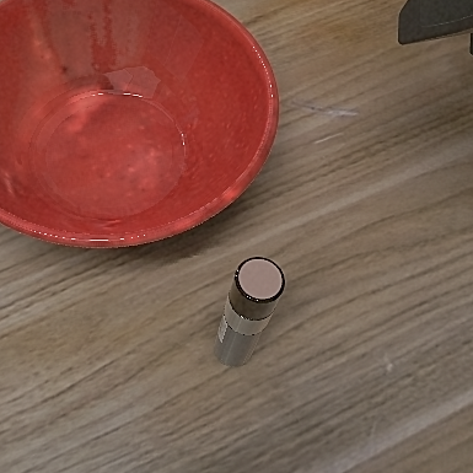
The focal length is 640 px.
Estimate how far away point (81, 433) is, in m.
0.267
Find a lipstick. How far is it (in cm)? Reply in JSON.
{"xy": [267, 277], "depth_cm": 22.5}
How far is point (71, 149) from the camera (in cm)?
34.1
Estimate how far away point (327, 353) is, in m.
0.289
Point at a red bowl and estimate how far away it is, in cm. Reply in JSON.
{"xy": [114, 92], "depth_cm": 36.2}
